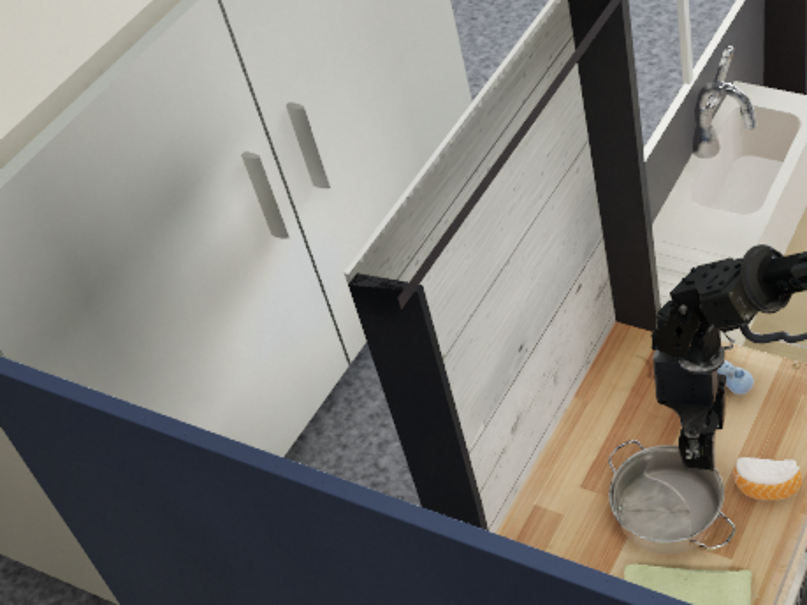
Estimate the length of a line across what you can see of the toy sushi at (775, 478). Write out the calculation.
Actual size ~ 5.6 cm
Edges: (734, 478), (801, 478)
Size in the image = 801 - 734 = 67 px
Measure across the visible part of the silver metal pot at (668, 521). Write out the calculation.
Actual size ~ 9.8 cm
Edges: (608, 496), (723, 496)
Size in the image = 723 - 608 = 115 px
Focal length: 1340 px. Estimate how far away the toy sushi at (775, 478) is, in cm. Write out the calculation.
Distance from the camera = focal length * actual size / size in the image = 1340 * 5.6 / 67 = 112.0 cm
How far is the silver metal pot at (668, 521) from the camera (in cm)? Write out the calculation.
Distance from the camera = focal length * actual size / size in the image = 1340 * 9.8 / 115 = 114.2 cm
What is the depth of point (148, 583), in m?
1.136
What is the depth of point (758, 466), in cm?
114.5
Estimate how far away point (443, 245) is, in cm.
85.6
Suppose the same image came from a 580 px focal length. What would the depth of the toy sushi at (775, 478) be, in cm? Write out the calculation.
Distance from the camera = focal length * actual size / size in the image = 580 * 5.6 / 67 = 48.5 cm
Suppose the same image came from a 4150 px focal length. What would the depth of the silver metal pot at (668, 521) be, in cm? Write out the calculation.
Distance from the camera = focal length * actual size / size in the image = 4150 * 9.8 / 115 = 353.7 cm
